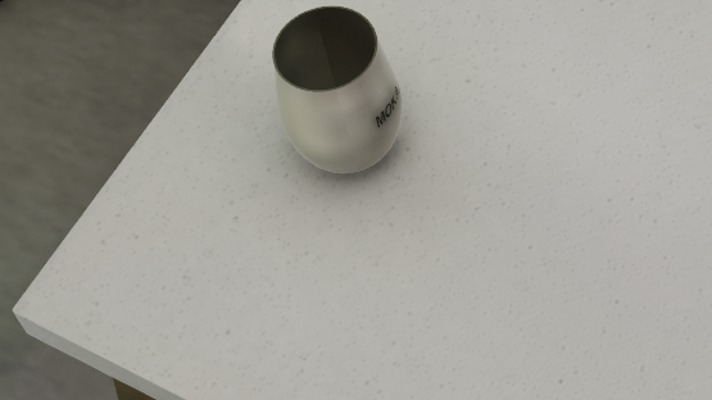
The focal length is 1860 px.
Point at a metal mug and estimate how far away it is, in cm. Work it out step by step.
Pixel: (347, 107)
Edge pixels: (309, 10), (362, 170)
Span in the image = √((362 - 309)² + (170 - 10)²) = 169 px
Real span ≈ 12.0 cm
Depth = focal length · real span / span in the image = 1860 · 12.0 / 169 = 132.1 cm
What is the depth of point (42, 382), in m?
2.387
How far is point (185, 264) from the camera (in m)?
1.338
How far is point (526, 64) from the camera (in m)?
1.370
